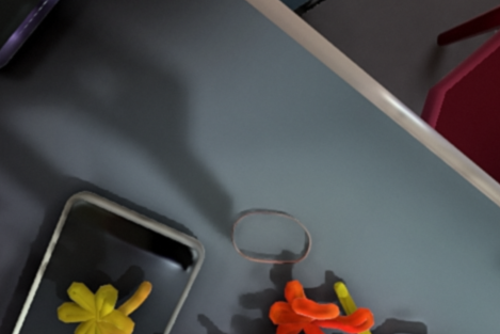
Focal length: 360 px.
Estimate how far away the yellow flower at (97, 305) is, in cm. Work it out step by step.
Physical span ≈ 3.6 cm
Opposite edges: (67, 292), (133, 321)
Apparent span = sqrt((133 - 67)^2 + (321 - 292)^2) = 72 px
Distance from the camera = focal length * physical span / apparent span = 360 * 3.6 / 72 = 18.0 cm
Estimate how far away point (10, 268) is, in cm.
21.0
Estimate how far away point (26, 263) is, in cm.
21.0
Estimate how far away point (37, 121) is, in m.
0.197
